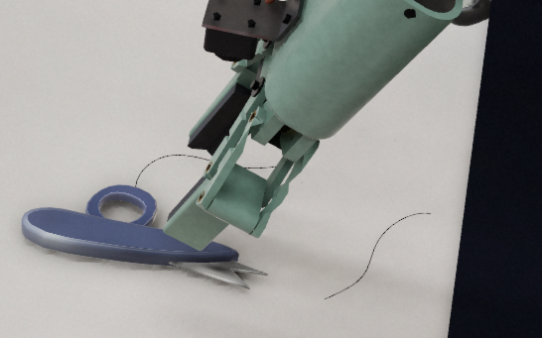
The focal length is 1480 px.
For this image, determine the depth of the blue thread snips at (42, 229). 30.9 inches.
Does the spot at (300, 44) appear closer to the camera than the spot at (492, 170) in this picture? Yes.
The spot at (284, 85) and the spot at (216, 266): which is further from the camera? The spot at (216, 266).
